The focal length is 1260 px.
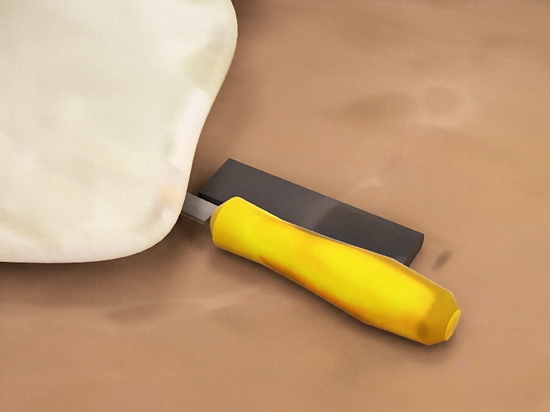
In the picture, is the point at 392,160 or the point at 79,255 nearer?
the point at 79,255

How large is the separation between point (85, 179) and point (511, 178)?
264mm

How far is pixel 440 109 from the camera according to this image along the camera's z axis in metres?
0.811

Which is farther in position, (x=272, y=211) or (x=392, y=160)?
(x=392, y=160)

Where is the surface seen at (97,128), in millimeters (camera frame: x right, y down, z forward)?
(-94, -41, 669)

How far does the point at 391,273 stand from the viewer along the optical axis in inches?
26.14

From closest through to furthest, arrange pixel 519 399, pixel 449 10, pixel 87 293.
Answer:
pixel 519 399 → pixel 87 293 → pixel 449 10

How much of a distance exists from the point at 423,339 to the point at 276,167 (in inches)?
6.54

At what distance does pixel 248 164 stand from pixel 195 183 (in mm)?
36

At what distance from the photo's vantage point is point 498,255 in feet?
2.367

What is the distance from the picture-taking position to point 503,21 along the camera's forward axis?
0.878 meters

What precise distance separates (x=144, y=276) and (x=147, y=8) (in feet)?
0.489

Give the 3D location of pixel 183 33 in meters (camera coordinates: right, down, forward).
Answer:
(-0.051, -0.096, 0.701)

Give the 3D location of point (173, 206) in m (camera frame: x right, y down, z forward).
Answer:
(-0.054, 0.000, 0.668)

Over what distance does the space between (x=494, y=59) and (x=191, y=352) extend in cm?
31.5

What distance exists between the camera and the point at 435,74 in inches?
32.92

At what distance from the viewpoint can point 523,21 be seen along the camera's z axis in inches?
34.53

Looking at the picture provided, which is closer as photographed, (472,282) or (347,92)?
(472,282)

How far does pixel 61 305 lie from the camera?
27.36 inches

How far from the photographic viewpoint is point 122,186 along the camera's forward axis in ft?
2.183

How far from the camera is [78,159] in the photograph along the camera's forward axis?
66.5 centimetres

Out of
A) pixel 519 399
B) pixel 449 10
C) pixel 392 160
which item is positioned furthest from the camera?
pixel 449 10

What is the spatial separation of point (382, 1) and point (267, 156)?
18.0cm
